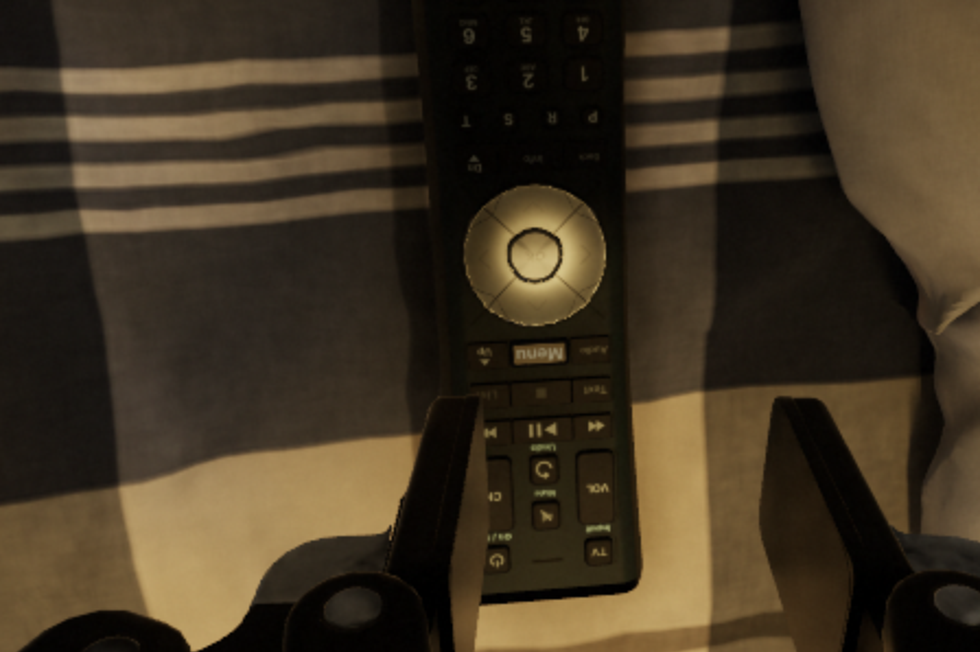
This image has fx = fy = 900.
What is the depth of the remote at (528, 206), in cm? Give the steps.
Real size ≈ 4.7 cm
Endpoints: (429, 209), (625, 205)
Size in the image = √((625 − 429)² + (209 − 205)²) = 196 px
Depth = focal length × real size / size in the image = 900 × 4.7 / 196 = 21.6 cm
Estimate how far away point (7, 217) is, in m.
0.20
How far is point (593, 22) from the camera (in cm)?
19.9
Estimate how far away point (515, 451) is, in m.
0.23
